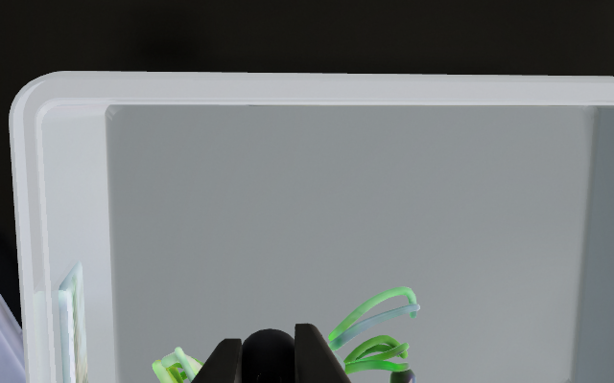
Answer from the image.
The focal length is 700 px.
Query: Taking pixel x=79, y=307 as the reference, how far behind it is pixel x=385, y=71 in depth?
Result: About 62 mm.
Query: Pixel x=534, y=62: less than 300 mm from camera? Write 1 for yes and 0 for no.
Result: 1
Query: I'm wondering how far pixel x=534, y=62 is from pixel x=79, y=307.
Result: About 154 mm.
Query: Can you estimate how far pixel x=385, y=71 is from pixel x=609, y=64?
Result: About 75 mm.
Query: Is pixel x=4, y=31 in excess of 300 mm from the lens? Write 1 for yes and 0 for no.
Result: 0
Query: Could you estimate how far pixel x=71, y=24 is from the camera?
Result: About 193 mm.
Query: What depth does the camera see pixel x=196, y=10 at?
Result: About 199 mm.
